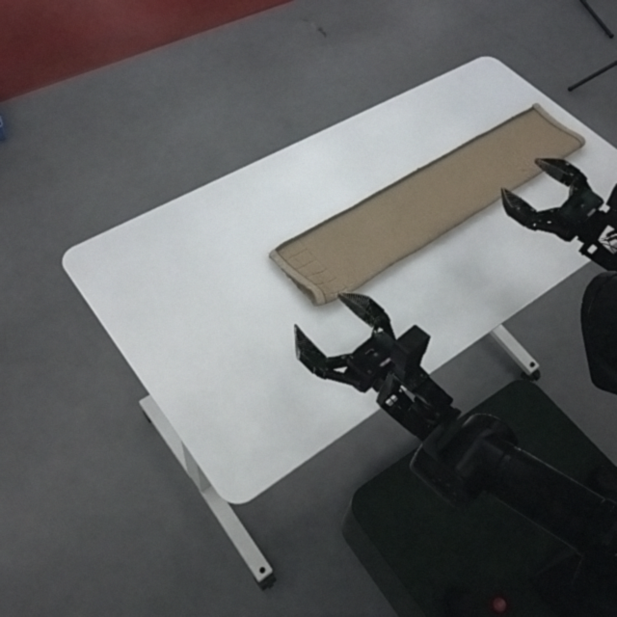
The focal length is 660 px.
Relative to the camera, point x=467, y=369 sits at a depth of 2.09 m.
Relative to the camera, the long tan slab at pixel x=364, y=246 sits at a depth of 1.31 m.
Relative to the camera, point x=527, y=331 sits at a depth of 2.19 m.
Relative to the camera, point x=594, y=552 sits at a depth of 0.77 m.
